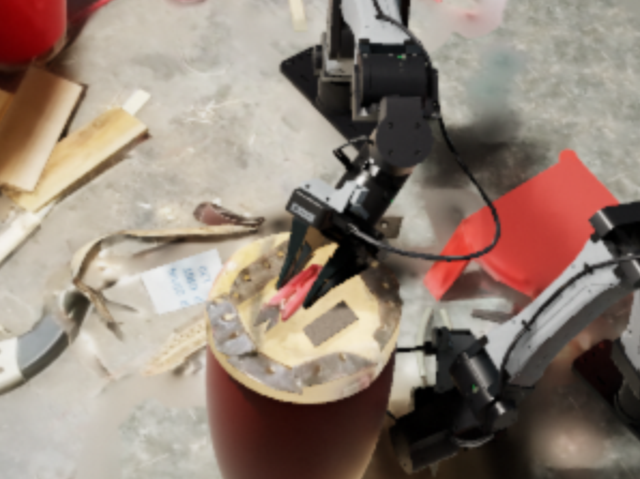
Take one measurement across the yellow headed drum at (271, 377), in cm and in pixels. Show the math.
Actual size ~ 19.5 cm
Opposite edges: (204, 369), (390, 393)
Size in the image = sqrt((390 - 204)**2 + (393 - 369)**2) = 188 px
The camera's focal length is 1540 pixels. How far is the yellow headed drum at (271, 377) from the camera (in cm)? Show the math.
Distance from the camera = focal length * actual size / size in the image = 1540 * 19.5 / 188 = 159.7 cm
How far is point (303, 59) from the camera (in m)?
2.212
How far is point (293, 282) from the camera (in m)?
1.564
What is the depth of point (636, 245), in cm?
165.9
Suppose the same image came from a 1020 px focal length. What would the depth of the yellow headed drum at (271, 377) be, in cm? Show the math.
Distance from the camera = focal length * actual size / size in the image = 1020 * 19.5 / 188 = 105.8 cm
